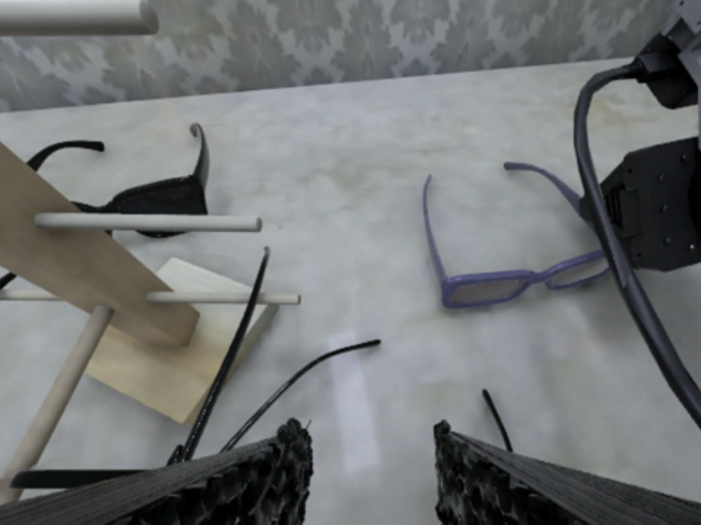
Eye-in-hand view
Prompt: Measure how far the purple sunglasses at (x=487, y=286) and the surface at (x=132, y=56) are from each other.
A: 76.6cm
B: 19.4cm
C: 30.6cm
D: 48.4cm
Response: D: 48.4cm

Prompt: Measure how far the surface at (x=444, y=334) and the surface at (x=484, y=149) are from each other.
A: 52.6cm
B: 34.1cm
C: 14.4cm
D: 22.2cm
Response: D: 22.2cm

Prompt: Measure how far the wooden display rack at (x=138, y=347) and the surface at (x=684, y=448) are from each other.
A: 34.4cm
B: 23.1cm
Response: A: 34.4cm

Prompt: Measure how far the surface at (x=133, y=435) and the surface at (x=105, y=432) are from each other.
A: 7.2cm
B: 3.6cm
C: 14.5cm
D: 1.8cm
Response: D: 1.8cm

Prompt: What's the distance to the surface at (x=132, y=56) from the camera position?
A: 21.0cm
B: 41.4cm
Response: B: 41.4cm

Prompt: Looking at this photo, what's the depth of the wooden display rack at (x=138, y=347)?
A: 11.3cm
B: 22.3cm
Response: B: 22.3cm

